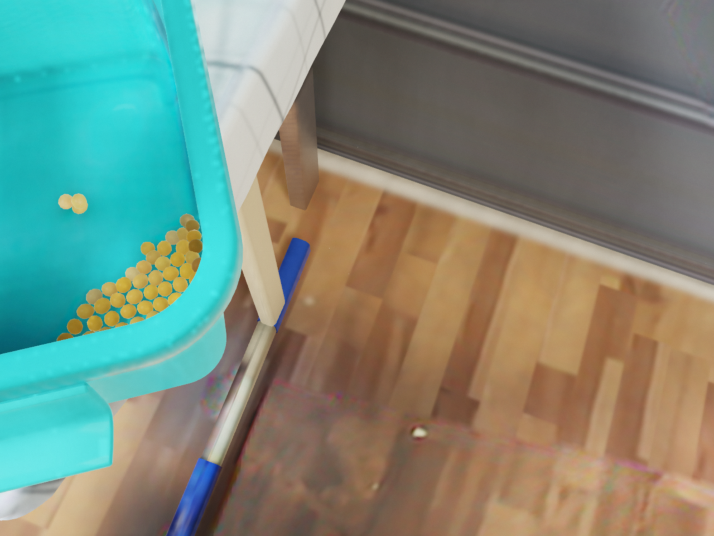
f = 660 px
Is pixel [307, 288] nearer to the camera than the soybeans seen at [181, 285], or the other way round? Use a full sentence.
Out of the soybeans seen at [181, 285] and pixel [307, 288], closest to the camera is the soybeans seen at [181, 285].
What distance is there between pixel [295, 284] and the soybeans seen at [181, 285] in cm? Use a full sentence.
The Euclidean distance from pixel [295, 284] to the soybeans seen at [181, 285] measures 78.6 centimetres.
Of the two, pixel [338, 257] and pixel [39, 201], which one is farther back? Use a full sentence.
Of pixel [338, 257] and pixel [39, 201], the one sitting further away is pixel [338, 257].
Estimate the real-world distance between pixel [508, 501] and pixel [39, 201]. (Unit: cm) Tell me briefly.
Going straight from pixel [508, 501] to pixel [39, 201] covers 85.2 centimetres.
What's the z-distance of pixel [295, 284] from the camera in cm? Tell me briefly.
Along the camera's viewing axis, pixel [295, 284] is 104.3 centimetres out.
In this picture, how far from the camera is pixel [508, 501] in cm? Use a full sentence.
From the viewpoint of this photo, pixel [508, 501] is 96.0 centimetres away.
